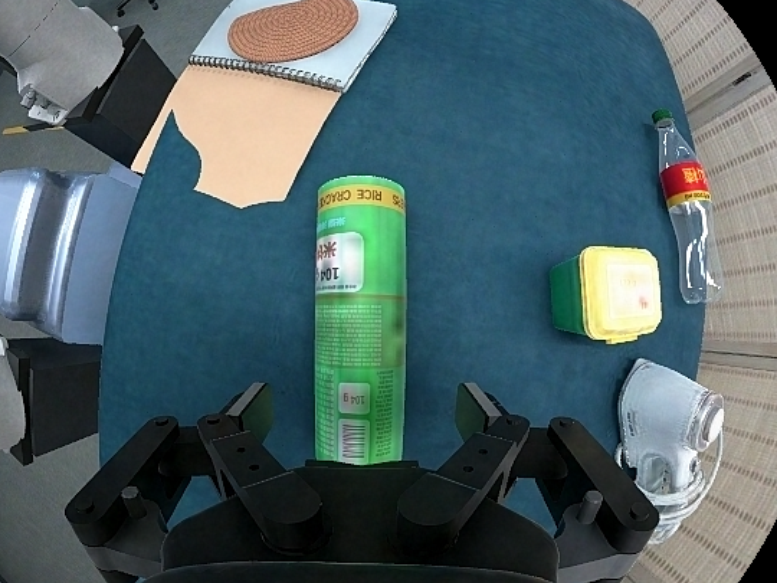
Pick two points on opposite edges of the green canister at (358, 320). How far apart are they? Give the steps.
True span: about 6.0 cm
Endpoints: (315, 320), (405, 320)
Apparent span = 405 - 315 = 90 px
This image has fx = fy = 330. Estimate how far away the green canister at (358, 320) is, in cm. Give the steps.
Distance = focal length * true span / apparent span = 330 * 6.0 / 90 = 22.0 cm
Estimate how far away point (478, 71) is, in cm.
27.2
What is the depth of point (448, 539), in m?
0.049
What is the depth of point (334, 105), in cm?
27.6
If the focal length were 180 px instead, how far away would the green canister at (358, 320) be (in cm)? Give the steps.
Distance = focal length * true span / apparent span = 180 * 6.0 / 90 = 12.0 cm
